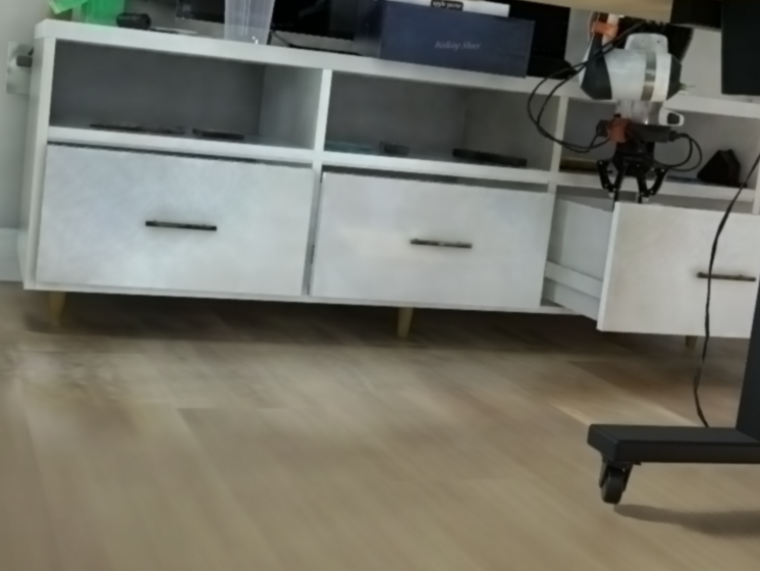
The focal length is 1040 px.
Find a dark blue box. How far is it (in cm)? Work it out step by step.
Location: (410, 34)
Endpoints: (355, 25), (530, 50)
Span in pixels = √((530 − 355)² + (50 − 25)²) = 177 px
Physical span ≈ 37.9 cm
Depth = focal length × physical span / span in pixels = 1040 × 37.9 / 177 = 222.7 cm
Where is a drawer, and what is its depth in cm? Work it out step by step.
Location: (123, 225)
Endpoints: (169, 288), (181, 156)
Span in pixels = √((181 − 169)² + (288 − 156)²) = 133 px
Physical span ≈ 25.7 cm
Depth = focal length × physical span / span in pixels = 1040 × 25.7 / 133 = 201.0 cm
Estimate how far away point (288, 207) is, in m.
2.058
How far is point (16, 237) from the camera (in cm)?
238.0
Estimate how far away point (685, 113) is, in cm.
265.9
